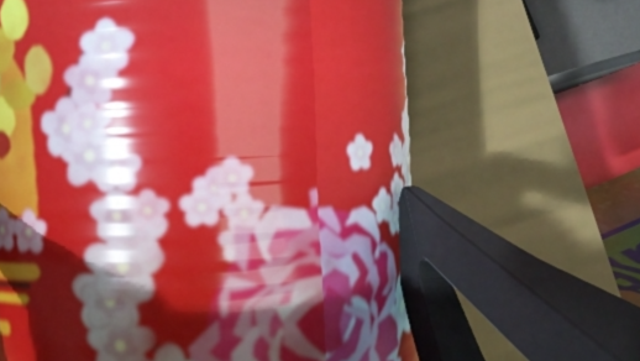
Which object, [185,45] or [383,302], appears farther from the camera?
[383,302]

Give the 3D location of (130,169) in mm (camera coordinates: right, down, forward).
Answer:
(-32, -2, 93)

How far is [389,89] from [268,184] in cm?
3.7

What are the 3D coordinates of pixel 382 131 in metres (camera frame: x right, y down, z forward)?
(0.012, -0.010, 0.118)

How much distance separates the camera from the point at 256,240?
0.10 metres

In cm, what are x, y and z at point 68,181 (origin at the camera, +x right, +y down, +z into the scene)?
(-4.3, 0.0, 9.4)

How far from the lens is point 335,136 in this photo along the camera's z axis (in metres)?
0.11

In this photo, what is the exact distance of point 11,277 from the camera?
9.9cm

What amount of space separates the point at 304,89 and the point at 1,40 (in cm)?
5.7

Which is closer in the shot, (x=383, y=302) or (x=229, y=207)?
(x=229, y=207)

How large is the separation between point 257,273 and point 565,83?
553 millimetres

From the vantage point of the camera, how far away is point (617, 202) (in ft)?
1.75

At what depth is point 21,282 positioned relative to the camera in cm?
9.8

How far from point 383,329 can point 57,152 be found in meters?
0.07

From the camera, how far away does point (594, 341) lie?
7.3 cm

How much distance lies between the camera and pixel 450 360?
109 mm

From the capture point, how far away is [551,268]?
0.293ft

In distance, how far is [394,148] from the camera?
12.3cm

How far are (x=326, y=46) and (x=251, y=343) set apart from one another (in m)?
0.05

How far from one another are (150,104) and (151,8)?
16mm
